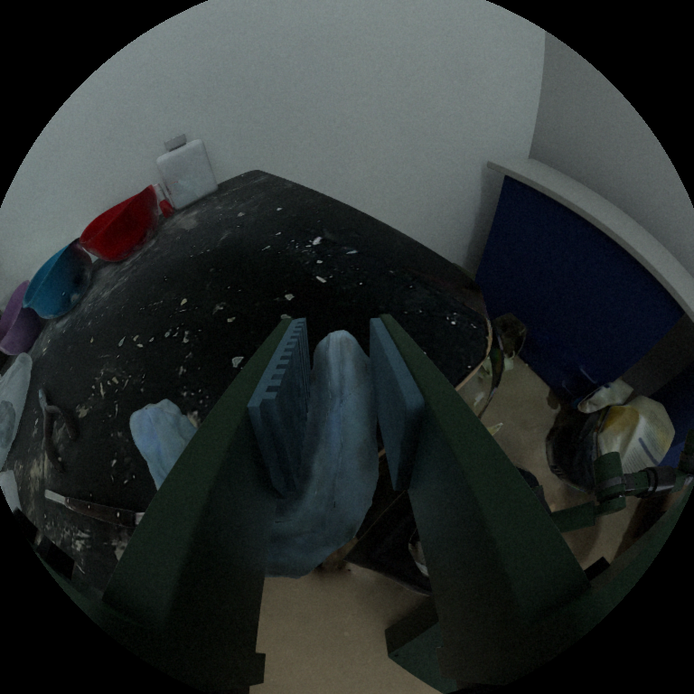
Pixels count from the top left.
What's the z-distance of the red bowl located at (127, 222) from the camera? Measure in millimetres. around 204 mm
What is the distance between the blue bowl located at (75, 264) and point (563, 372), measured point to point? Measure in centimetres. around 159.5 cm
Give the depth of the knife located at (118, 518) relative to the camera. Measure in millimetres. around 77 mm
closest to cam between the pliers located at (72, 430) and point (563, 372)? the pliers located at (72, 430)
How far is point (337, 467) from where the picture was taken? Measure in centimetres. around 6.0 cm
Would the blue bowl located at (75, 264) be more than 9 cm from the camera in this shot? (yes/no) yes
